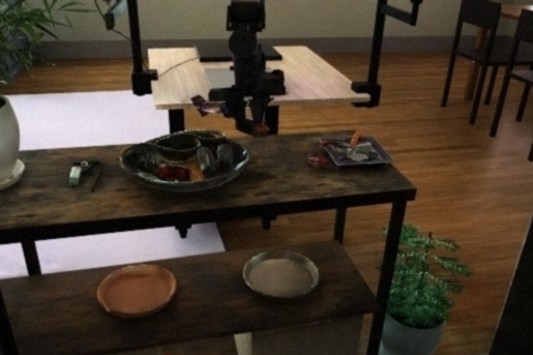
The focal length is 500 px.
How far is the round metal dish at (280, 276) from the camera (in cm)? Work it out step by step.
True size ≈ 20.3 cm
Edges: (243, 276), (319, 276)
Apparent size = 319 - 243 = 76 px
Distance = focal length * true size / apparent size = 500 * 20.3 / 76 = 133.6 cm
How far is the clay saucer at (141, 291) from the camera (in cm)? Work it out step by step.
True size ≈ 19.2 cm
Edges: (97, 296), (176, 286)
Apparent size = sqrt((176 - 97)^2 + (296 - 286)^2) = 80 px
Distance = focal length * true size / apparent size = 500 * 19.2 / 80 = 120.0 cm
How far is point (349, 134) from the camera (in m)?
1.357
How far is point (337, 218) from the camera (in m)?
1.483
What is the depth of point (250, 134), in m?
1.107
